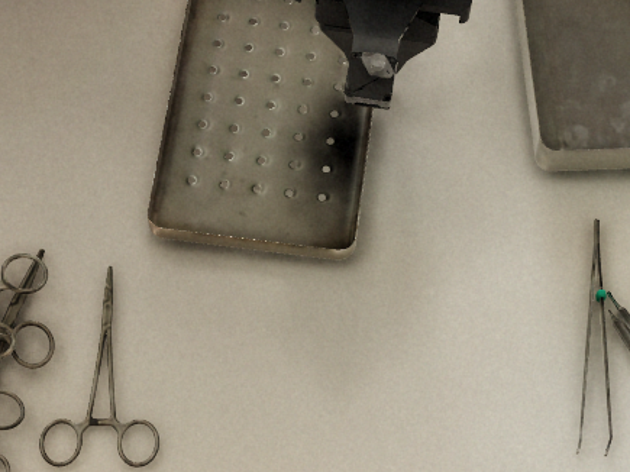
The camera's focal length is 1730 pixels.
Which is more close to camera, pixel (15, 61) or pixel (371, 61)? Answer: pixel (371, 61)
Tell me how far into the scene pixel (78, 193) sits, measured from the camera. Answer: approximately 105.5 cm
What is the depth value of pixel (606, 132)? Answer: approximately 108.1 cm
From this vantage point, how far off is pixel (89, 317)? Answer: approximately 101.8 cm
